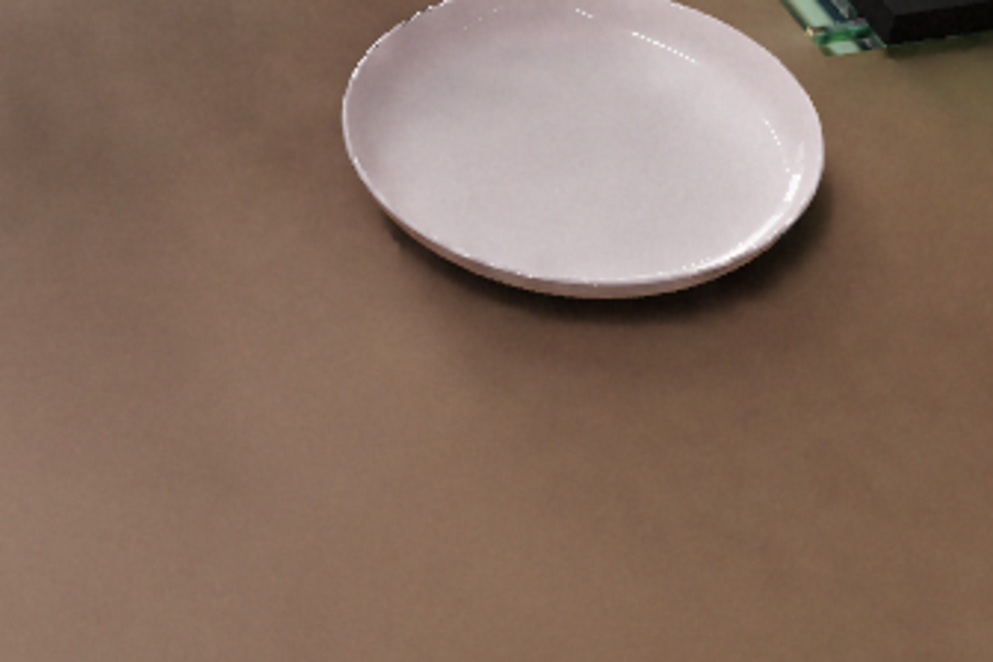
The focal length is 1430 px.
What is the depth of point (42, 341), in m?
0.472
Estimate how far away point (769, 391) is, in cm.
49.5
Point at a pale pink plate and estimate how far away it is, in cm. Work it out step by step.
Location: (601, 119)
Edge pixels: (345, 140), (823, 140)
Size in pixels = 823 - 345 = 478 px
True size: about 18.5 cm
Distance = focal length * true size / size in pixels = 1430 * 18.5 / 478 = 55.3 cm
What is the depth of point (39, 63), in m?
0.566
